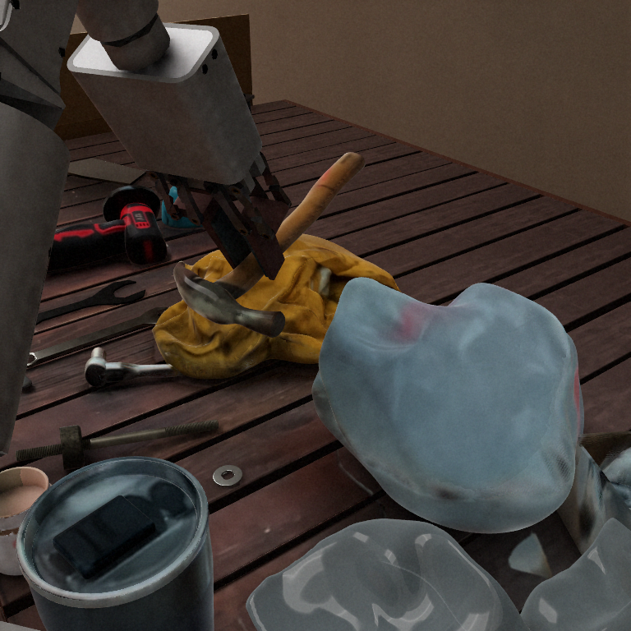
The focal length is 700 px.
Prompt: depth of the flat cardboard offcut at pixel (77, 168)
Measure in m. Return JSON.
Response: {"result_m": 1.269}

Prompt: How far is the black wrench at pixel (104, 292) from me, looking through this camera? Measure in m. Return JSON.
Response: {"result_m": 0.869}

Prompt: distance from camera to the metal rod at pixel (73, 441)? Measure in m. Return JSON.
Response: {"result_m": 0.586}

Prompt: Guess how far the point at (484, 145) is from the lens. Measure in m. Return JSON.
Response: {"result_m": 1.689}

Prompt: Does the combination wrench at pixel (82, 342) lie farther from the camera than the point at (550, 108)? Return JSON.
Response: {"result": false}

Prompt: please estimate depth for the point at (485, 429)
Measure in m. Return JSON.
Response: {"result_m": 0.458}

